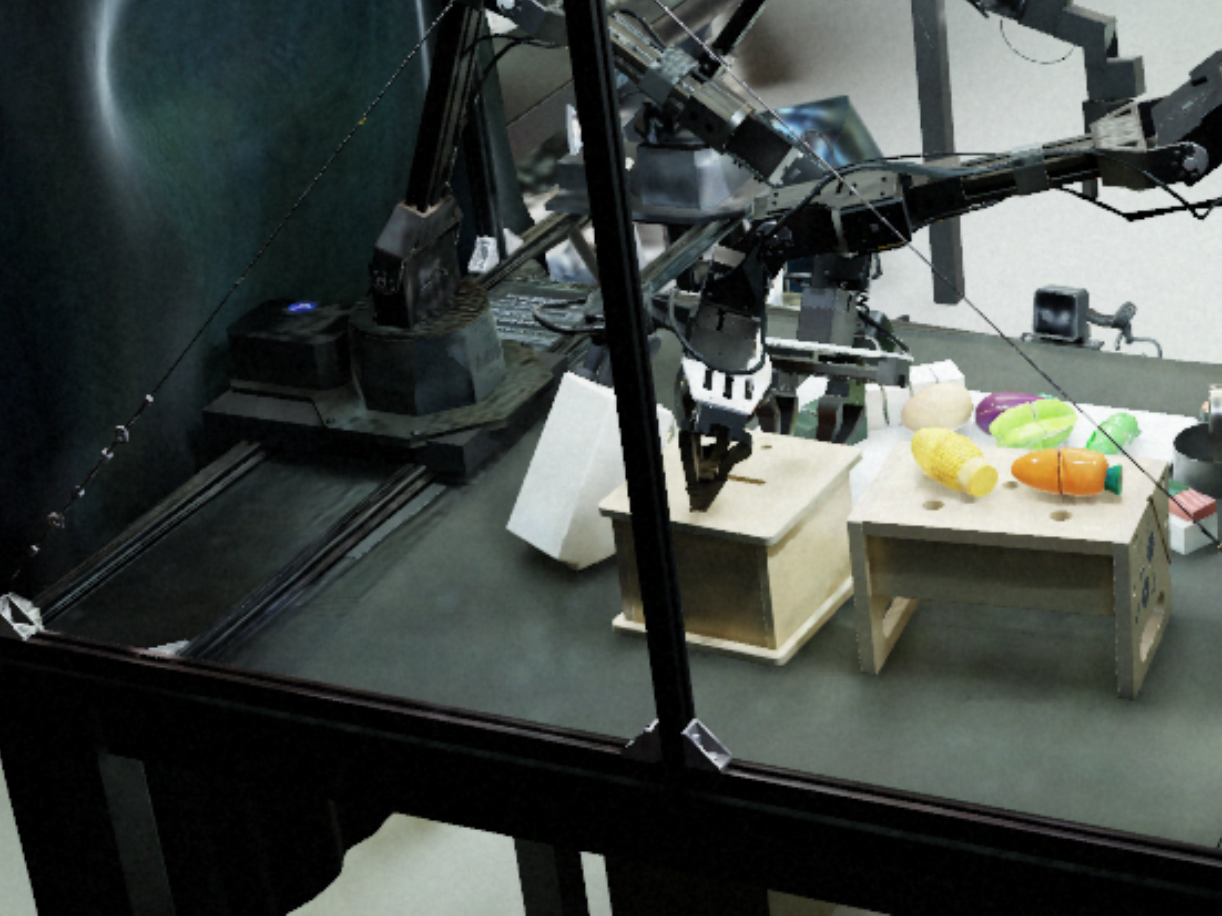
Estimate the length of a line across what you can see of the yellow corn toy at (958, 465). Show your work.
Actual span ≈ 4.9 cm
Edges: (939, 446), (987, 494)
Apparent span = sqrt((987 - 939)^2 + (494 - 446)^2) = 68 px
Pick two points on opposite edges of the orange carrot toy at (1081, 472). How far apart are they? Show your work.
Actual span ≈ 4.7 cm
Edges: (1058, 469), (1123, 478)
Apparent span = sqrt((1123 - 1058)^2 + (478 - 469)^2) = 66 px
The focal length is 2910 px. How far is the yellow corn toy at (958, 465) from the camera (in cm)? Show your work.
Depth = focal length * actual span / apparent span = 2910 * 4.9 / 68 = 209.7 cm
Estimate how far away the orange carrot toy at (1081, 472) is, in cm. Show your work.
Depth = focal length * actual span / apparent span = 2910 * 4.7 / 66 = 207.2 cm
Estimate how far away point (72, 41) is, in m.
2.302
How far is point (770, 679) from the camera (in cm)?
214.9
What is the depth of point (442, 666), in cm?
221.2
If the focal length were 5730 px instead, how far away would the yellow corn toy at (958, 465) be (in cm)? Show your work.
Depth = focal length * actual span / apparent span = 5730 * 4.9 / 68 = 412.9 cm
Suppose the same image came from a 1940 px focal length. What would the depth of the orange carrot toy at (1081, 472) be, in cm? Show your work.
Depth = focal length * actual span / apparent span = 1940 * 4.7 / 66 = 138.2 cm
